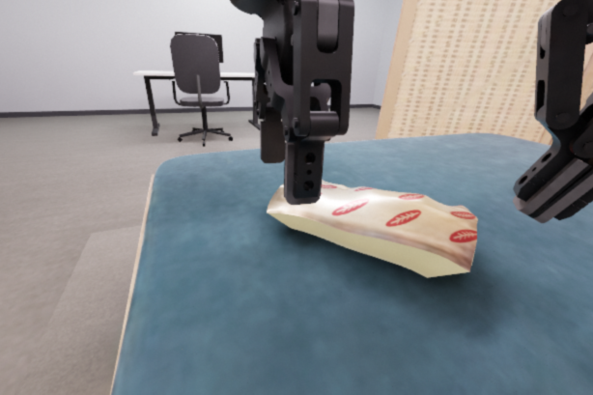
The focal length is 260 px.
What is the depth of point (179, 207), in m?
0.250
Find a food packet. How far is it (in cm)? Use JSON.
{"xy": [370, 229], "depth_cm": 18.1}
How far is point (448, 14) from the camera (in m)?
0.626
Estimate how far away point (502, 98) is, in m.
0.695
